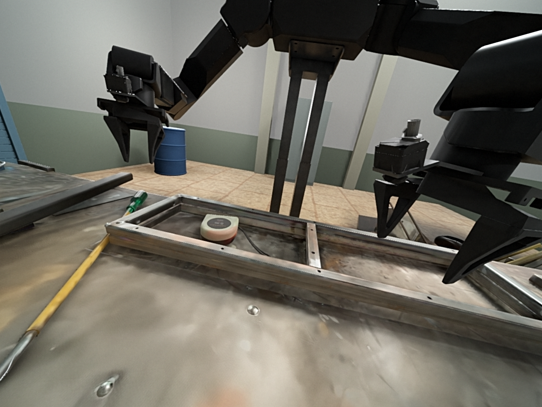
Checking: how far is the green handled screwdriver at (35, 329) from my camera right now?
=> 0.147 m
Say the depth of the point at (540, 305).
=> 0.221 m
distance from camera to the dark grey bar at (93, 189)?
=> 0.366 m
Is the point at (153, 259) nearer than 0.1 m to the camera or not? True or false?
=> false
